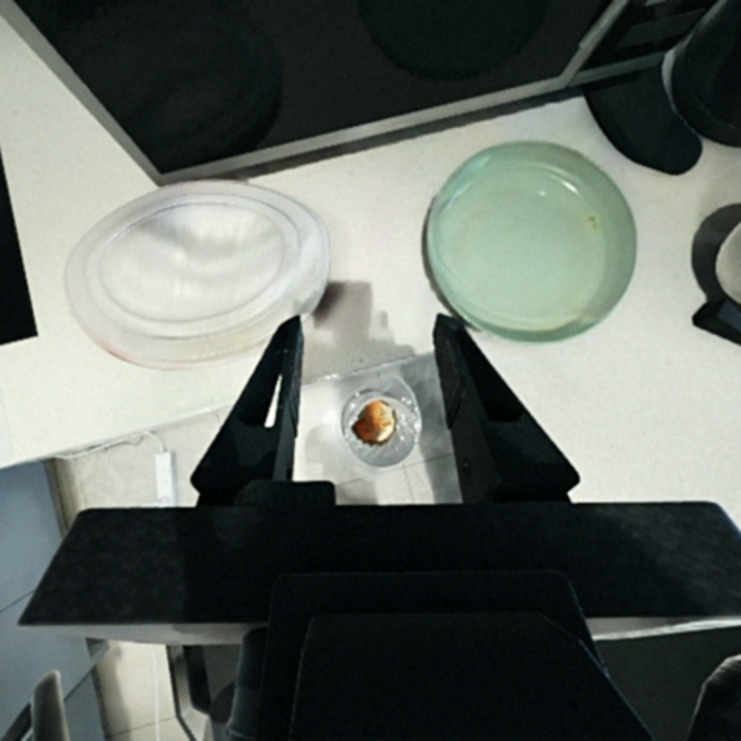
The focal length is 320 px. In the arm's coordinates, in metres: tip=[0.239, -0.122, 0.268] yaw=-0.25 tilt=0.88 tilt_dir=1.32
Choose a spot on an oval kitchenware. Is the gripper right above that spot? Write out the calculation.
Oval kitchenware: at (241, 257)
Where the gripper would land: (354, 365)
Gap right in the image ≈ -0.099 m
Gap up in the image ≈ 0.093 m
Image right, in the arm's axes = (cos(yaw), sin(yaw)) = (cos(-0.25), sin(-0.25)) = (0.969, -0.247)
Image up, in the arm's axes = (-sin(yaw), cos(yaw)) = (0.247, 0.969)
Move = gap right · image right + gap up · image up = -0.099 · (0.969, -0.247) + 0.093 · (0.247, 0.969) = (-0.073, 0.115) m
Goal = tip + move = (0.239, -0.122) + (-0.073, 0.115) = (0.166, -0.007) m
Length of the move = √((-0.073)² + 0.115²) = 0.136 m
Lined up (within 0.02 m)? 0.136 ≥ 0.02, so no
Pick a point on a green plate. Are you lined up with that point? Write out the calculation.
Green plate: at (565, 260)
Where the gripper would land: (354, 365)
Gap right in the image ≈ 0.221 m
Gap up in the image ≈ 0.107 m
Image right, in the arm's axes = (cos(yaw), sin(yaw)) = (cos(-0.25), sin(-0.25)) = (0.969, -0.247)
Image up, in the arm's axes = (-sin(yaw), cos(yaw)) = (0.247, 0.969)
Move = gap right · image right + gap up · image up = 0.221 · (0.969, -0.247) + 0.107 · (0.247, 0.969) = (0.241, 0.049) m
Goal = tip + move = (0.239, -0.122) + (0.241, 0.049) = (0.480, -0.073) m
Length of the move = √(0.241² + 0.049²) = 0.246 m
Lined up (within 0.02 m)? 0.246 ≥ 0.02, so no
